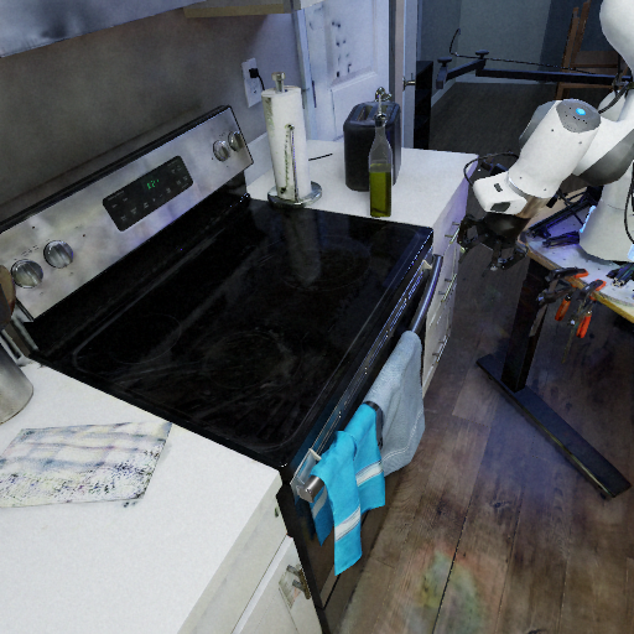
point (406, 291) camera depth ... 108.3 cm
the olive oil bottle located at (383, 156) camera depth ... 113.0 cm
the paper towel roll located at (274, 114) camera depth ... 119.5 cm
point (326, 254) camera depth ... 113.5 cm
the white checkered cloth located at (129, 447) camera depth ... 75.2 cm
the bright turquoise cloth located at (351, 483) camera depth ... 80.2 cm
